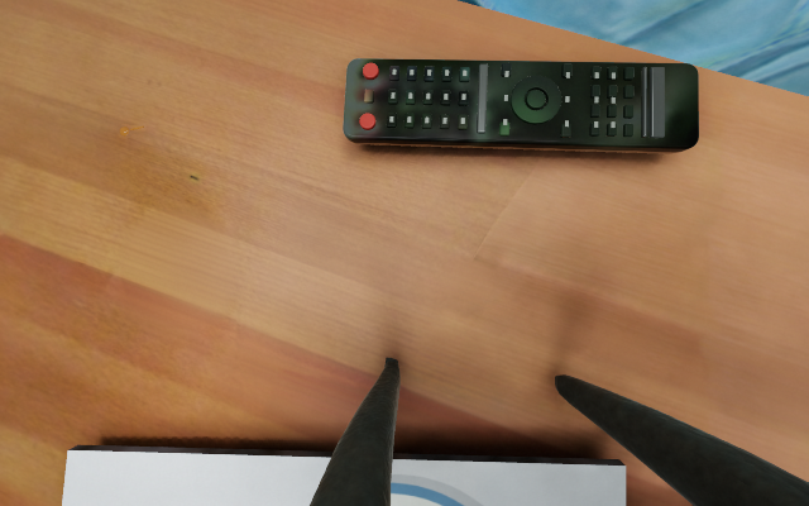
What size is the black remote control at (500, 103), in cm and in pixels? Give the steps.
Real size: about 17.2 cm
Edge pixels: (345, 99), (698, 109)
Apparent size = sqrt((698 - 345)^2 + (109 - 99)^2) = 353 px
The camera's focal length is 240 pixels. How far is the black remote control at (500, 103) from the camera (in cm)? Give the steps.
Depth = focal length * real size / apparent size = 240 * 17.2 / 353 = 11.7 cm
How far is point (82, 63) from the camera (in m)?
0.152
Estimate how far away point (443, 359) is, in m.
0.134
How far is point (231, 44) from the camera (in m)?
0.149
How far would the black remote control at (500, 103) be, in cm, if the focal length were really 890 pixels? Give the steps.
Depth = focal length * real size / apparent size = 890 * 17.2 / 353 = 43.4 cm
